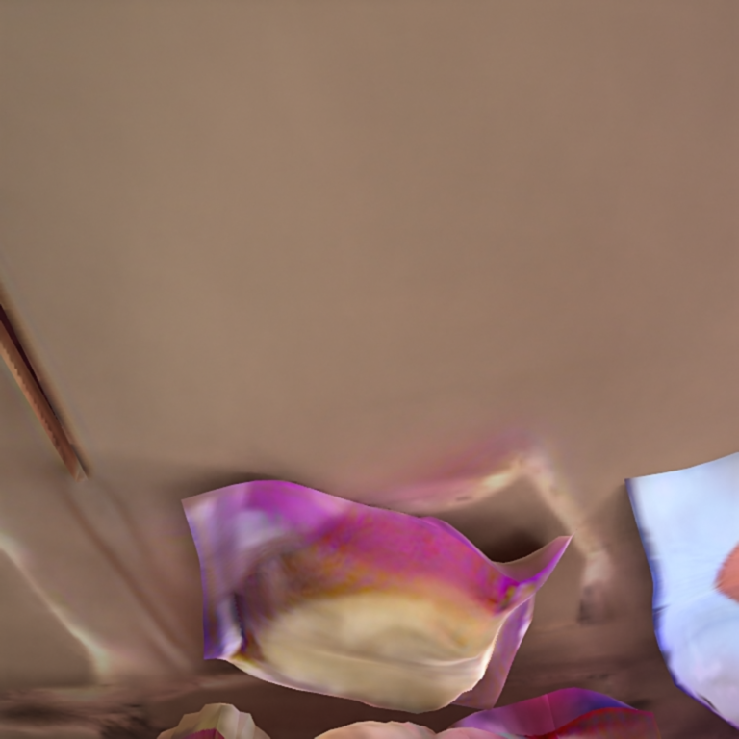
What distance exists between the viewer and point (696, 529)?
0.125 m

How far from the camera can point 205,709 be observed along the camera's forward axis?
15.0 centimetres

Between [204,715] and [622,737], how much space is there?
0.254 ft

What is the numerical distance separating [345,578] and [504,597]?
24 mm

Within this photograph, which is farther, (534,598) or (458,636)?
(534,598)

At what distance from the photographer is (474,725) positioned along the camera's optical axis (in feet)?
0.488

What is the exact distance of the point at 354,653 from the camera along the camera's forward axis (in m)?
0.127

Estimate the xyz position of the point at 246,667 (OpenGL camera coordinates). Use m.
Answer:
(-0.022, -0.053, -0.143)

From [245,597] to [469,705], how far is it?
5.3 centimetres

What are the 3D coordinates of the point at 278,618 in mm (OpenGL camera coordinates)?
(-14, -38, -124)

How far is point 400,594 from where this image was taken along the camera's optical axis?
12.0cm

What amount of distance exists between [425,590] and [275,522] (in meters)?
0.025

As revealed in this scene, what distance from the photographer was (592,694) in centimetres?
15.5

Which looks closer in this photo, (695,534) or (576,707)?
(695,534)

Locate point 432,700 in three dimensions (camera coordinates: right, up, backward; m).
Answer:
(0.011, -0.057, -0.139)

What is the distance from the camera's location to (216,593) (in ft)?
0.407

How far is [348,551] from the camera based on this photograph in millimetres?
122

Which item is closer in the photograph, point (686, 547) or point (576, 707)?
point (686, 547)

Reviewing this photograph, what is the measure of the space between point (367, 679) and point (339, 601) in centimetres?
2.7

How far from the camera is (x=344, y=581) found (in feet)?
0.392
